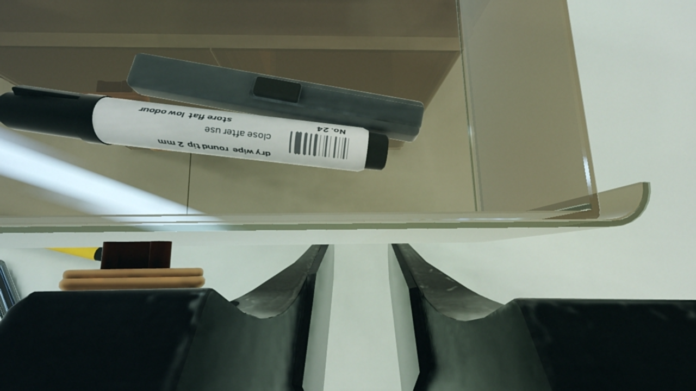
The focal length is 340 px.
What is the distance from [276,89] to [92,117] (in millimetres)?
59

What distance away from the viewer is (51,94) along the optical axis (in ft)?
0.363

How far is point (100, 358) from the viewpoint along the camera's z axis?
0.030 m

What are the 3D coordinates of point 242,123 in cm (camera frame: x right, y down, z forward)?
(-3.4, -2.4, 11.1)

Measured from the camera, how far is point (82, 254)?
0.820 feet

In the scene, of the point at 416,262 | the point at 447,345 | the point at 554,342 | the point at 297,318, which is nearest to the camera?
the point at 554,342

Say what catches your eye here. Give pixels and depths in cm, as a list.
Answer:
- white marker (321,146): 11.1 cm
- dark grey slim bar (291,99): 11.6 cm

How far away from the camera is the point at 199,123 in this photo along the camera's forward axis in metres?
0.110

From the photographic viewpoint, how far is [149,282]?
83mm

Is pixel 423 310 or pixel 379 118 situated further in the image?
pixel 379 118

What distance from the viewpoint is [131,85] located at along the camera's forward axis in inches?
4.70

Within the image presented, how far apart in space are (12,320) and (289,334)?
0.048 metres

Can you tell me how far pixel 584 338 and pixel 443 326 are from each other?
0.035 meters

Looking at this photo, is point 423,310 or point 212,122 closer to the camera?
point 423,310

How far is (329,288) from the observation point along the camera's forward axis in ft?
0.432

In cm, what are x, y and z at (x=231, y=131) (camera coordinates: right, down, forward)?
(-3.8, -2.1, 11.0)

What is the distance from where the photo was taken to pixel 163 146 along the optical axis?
0.114 m

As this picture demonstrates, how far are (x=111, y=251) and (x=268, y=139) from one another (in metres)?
0.053
